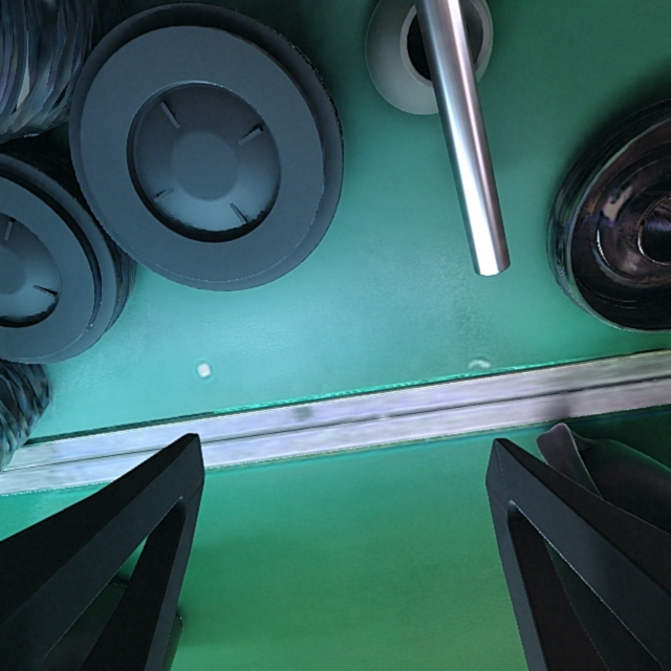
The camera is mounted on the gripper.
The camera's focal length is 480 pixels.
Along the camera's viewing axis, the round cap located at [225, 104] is 214mm out.
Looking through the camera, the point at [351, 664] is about 518mm away.
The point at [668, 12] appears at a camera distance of 239mm.
